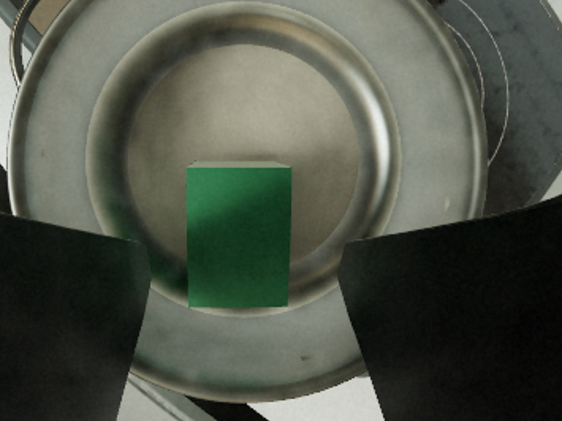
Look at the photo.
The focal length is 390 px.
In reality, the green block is 27mm wide.
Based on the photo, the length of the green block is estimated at 39mm.
